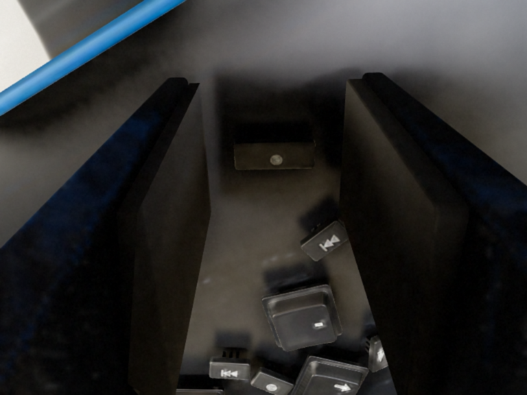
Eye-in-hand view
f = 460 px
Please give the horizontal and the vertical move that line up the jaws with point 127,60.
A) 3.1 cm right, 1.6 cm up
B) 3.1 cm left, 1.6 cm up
B
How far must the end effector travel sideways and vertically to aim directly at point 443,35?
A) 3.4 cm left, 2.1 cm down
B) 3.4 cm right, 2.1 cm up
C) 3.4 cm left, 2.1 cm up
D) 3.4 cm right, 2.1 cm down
B
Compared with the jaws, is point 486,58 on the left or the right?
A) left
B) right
B
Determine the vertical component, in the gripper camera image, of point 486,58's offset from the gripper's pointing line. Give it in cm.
1.6 cm up
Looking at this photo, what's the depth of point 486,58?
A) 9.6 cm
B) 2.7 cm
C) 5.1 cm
A
